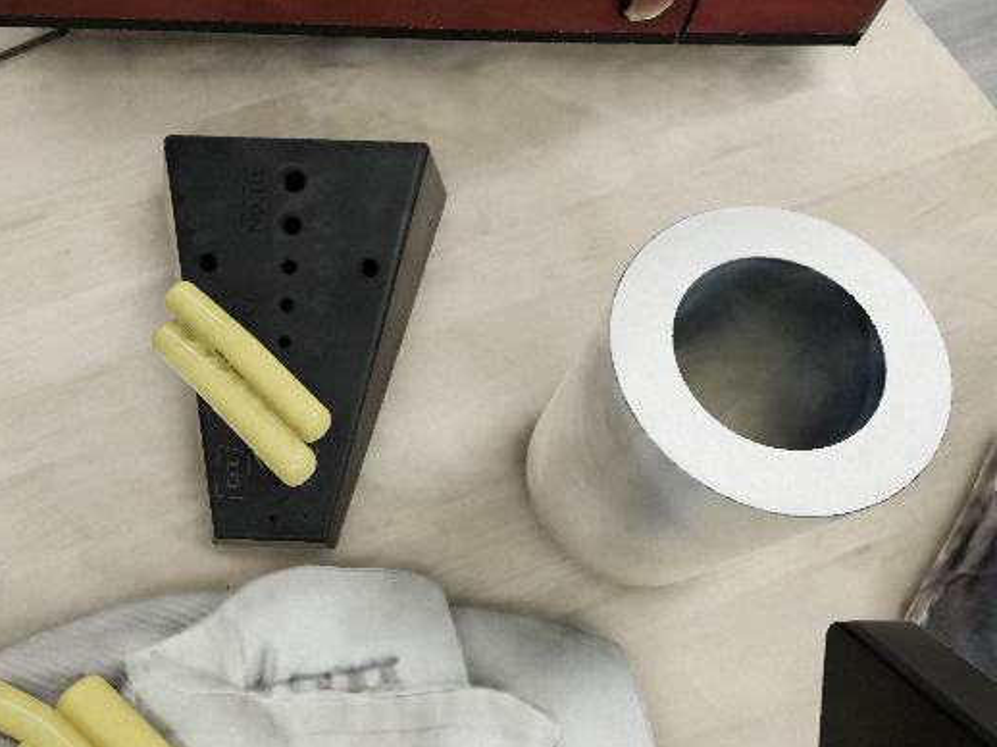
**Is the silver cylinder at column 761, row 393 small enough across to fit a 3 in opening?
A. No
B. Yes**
A.

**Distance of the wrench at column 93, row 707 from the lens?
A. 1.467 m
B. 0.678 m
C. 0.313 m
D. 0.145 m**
C.

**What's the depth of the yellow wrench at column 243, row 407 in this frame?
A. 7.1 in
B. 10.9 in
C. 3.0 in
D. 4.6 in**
B.

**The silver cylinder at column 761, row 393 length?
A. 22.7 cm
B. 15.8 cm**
B.

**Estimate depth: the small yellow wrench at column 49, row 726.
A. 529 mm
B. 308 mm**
B.

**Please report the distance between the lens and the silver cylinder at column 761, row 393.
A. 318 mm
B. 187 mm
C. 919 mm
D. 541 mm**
A.

